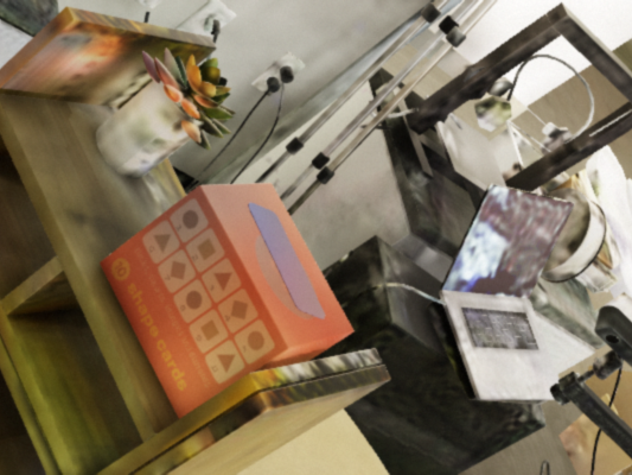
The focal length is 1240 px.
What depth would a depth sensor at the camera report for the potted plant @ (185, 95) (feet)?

Around 3.1 feet

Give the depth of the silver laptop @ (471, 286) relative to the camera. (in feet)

Around 8.2 feet

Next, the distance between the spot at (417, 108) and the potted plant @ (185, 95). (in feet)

Around 5.6 feet

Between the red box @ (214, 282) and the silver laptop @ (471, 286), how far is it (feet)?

Around 5.6 feet

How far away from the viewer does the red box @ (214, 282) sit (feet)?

Around 2.7 feet

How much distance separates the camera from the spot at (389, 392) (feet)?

Around 8.1 feet

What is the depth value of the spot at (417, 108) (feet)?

Around 8.5 feet

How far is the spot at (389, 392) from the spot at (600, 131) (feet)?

Around 2.6 feet

